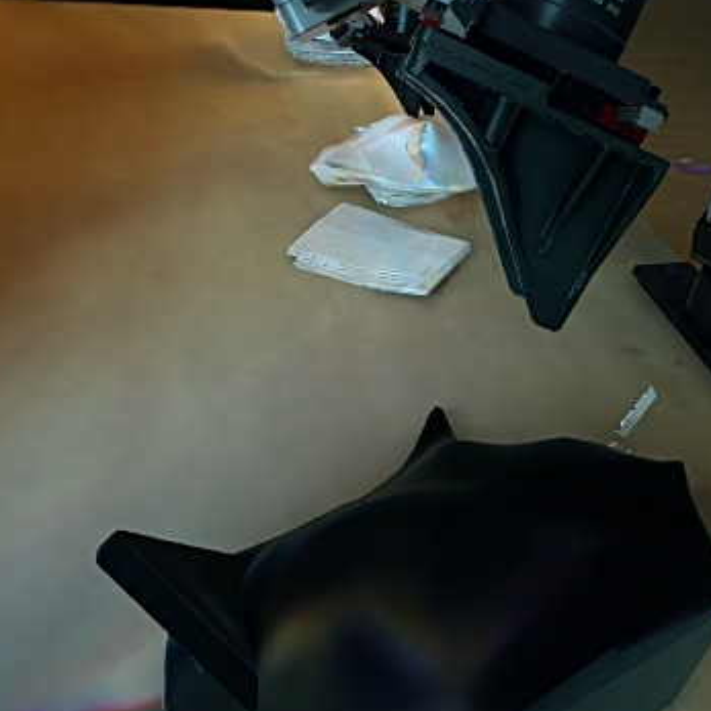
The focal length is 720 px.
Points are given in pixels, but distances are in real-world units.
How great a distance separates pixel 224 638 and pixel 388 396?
30.6 cm

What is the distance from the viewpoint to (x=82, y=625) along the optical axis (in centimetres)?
47.1

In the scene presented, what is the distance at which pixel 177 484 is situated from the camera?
548 mm

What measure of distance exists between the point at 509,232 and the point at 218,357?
424 millimetres

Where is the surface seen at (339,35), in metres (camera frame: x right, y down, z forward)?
(-0.018, -0.424, 0.911)

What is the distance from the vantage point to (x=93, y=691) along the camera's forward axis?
0.44 metres

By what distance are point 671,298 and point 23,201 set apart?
0.71 metres

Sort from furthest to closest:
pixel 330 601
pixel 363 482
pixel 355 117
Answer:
pixel 355 117 > pixel 363 482 > pixel 330 601

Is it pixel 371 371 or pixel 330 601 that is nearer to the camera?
pixel 330 601

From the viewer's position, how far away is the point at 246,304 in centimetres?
70.6

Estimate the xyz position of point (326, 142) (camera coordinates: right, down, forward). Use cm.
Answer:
(-3.5, -30.1, 97.9)

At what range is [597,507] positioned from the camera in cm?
36.7

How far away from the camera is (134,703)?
439 mm

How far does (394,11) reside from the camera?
33.41 inches

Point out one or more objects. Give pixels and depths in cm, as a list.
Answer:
- folded towel (349,244): 77.1 cm

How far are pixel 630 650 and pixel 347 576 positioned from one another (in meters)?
0.13

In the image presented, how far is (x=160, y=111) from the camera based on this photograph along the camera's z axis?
3.325 feet

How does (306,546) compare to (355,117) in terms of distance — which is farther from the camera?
(355,117)
